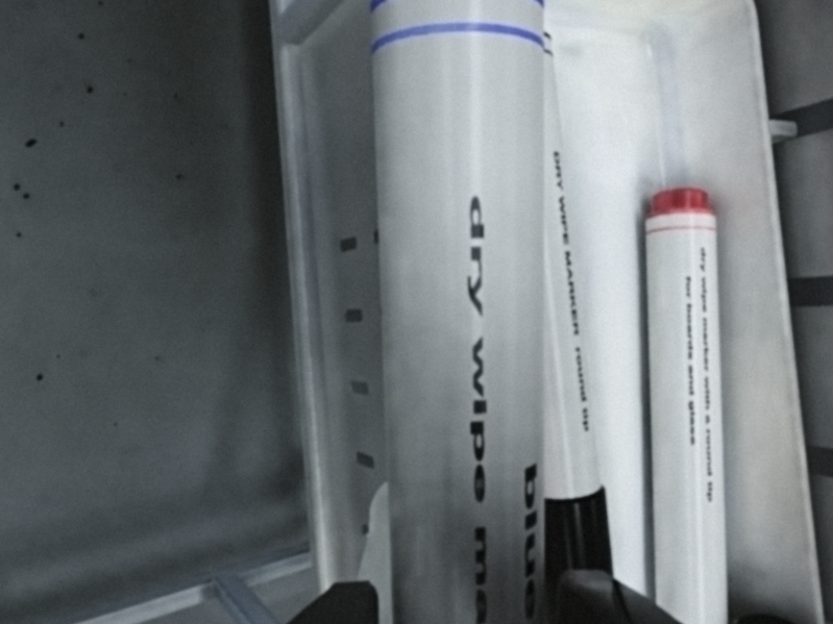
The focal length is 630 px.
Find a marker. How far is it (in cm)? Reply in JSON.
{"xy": [481, 297], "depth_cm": 5.5}
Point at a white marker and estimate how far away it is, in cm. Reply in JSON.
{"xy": [686, 301], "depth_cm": 15.1}
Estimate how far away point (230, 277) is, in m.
0.742
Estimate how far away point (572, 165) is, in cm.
15.8
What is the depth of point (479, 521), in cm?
5.7
